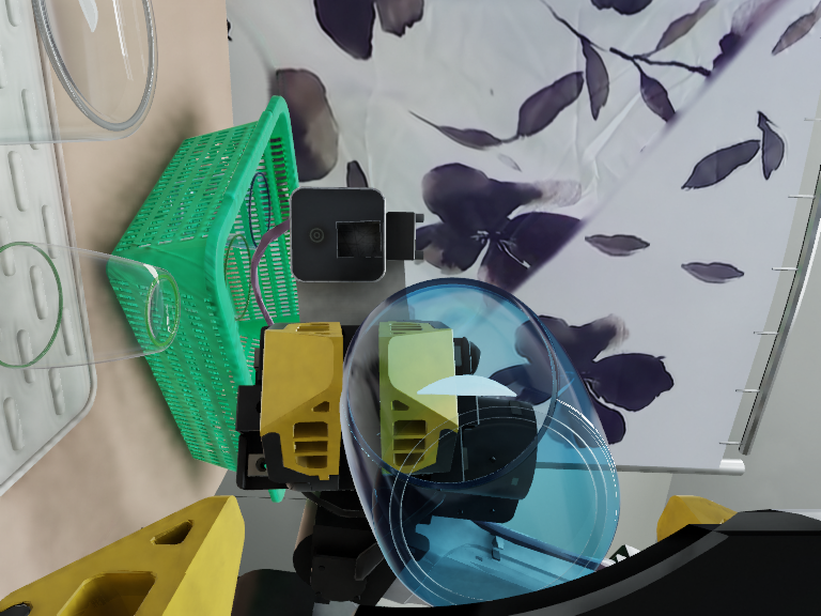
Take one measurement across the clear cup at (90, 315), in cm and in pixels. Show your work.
Real size ≈ 6.4 cm
Endpoints: (90, 250), (90, 364)
Apparent size = 364 − 250 = 114 px
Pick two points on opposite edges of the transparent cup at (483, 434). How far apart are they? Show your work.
Real size ≈ 5.3 cm
Endpoints: (352, 478), (591, 399)
Apparent size = √((591 − 352)² + (478 − 399)²) = 252 px
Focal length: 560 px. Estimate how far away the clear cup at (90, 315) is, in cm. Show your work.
Depth = focal length × real size ÷ apparent size = 560 × 6.4 ÷ 114 = 31.4 cm
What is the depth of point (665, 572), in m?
0.01
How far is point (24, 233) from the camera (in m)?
0.33
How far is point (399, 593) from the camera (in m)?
0.35
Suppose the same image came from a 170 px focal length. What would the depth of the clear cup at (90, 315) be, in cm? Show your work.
Depth = focal length × real size ÷ apparent size = 170 × 6.4 ÷ 114 = 9.5 cm
